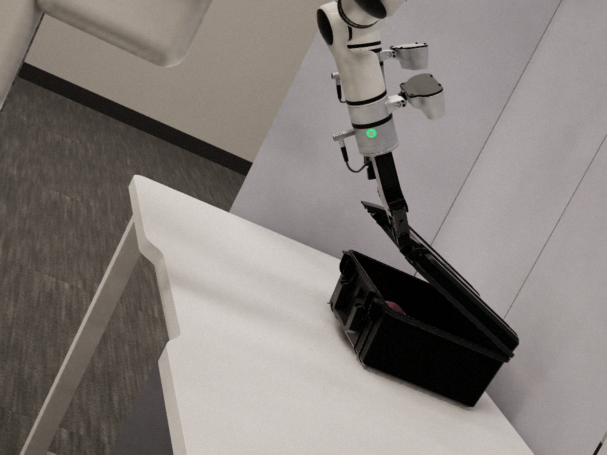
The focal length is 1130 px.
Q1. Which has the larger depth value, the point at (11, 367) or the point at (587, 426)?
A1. The point at (11, 367).

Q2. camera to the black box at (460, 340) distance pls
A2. 1.64m.

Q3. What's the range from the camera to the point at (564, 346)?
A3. 1.71m.

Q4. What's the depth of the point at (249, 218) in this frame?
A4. 2.21m.

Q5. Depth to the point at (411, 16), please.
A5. 2.15m.

